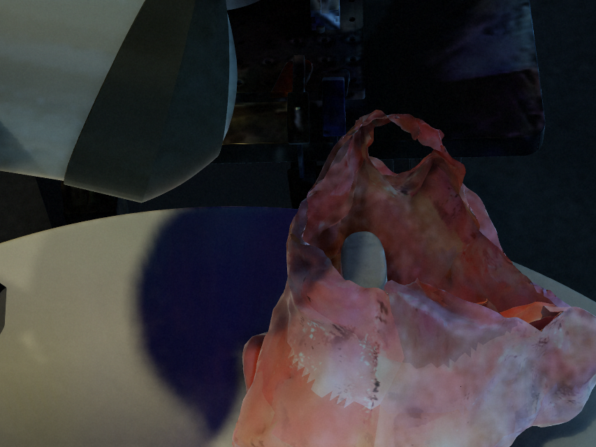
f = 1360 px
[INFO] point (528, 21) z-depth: 4.1 ft
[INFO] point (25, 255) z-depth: 3.4 ft
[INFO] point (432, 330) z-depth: 2.5 ft
